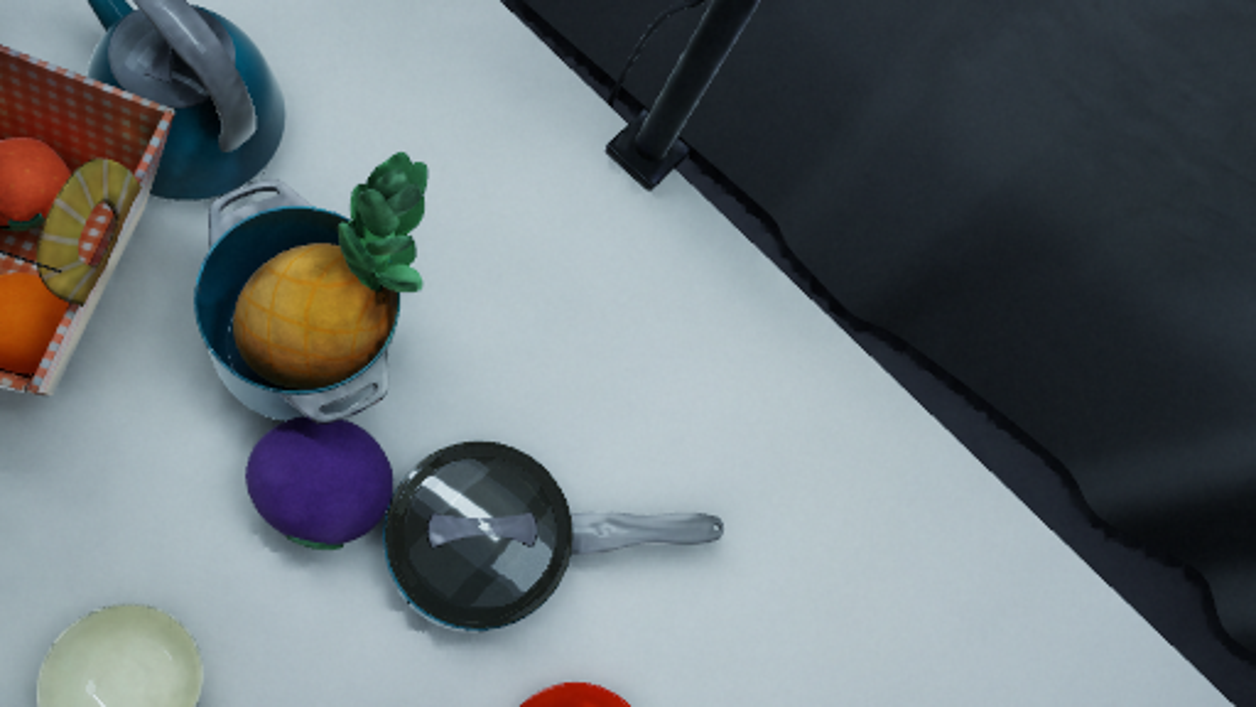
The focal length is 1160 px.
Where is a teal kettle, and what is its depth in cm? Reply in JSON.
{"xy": [222, 136], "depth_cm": 70.1}
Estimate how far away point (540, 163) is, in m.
0.81
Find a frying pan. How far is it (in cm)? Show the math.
Pixel: (619, 533)
Edges: (574, 532), (723, 532)
Size in pixels = 723 - 574 = 149 px
Actual size ≈ 9.6 cm
Depth = focal length · actual size / size in pixels = 1160 · 9.6 / 149 = 74.7 cm
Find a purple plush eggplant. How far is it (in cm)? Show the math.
Pixel: (344, 484)
Edges: (278, 424), (362, 537)
Size in pixels = √((362 - 278)² + (537 - 424)²) = 141 px
Actual size ≈ 8.1 cm
Depth = focal length · actual size / size in pixels = 1160 · 8.1 / 141 = 66.6 cm
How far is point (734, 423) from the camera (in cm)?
78.4
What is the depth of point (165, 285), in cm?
72.5
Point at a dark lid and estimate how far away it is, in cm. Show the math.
Pixel: (467, 536)
Edges: (385, 535), (573, 535)
Size in pixels = 573 - 385 = 188 px
Actual size ≈ 11.1 cm
Depth = focal length · actual size / size in pixels = 1160 · 11.1 / 188 = 68.5 cm
